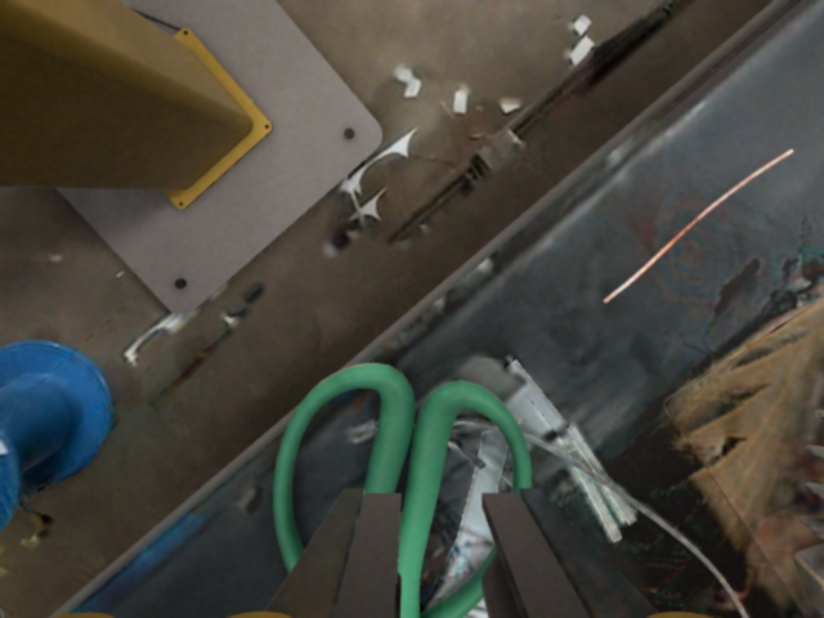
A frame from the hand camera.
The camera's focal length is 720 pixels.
relative position of pixel 822,590 wrt fingertips in gripper coords
[a] left: 134 mm / up: 48 mm / forward: 99 mm [b] right: 134 mm / down: 48 mm / forward: 99 mm [c] left: 134 mm / down: 48 mm / forward: 99 mm [d] right: 134 mm / up: 48 mm / forward: 99 mm
=> b
What's the planar correction from the current tool axis to pixel 397,431 in millimetres?
=> left: 11 mm / up: 6 mm
Is my hand nearer to the green handled scissors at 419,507 or to pixel 437,605?
[a] the green handled scissors [b] pixel 437,605
=> a
How far forward is pixel 397,431, measured from the fingertips along where the gripper points?
[a] 99 mm [b] 182 mm
=> a
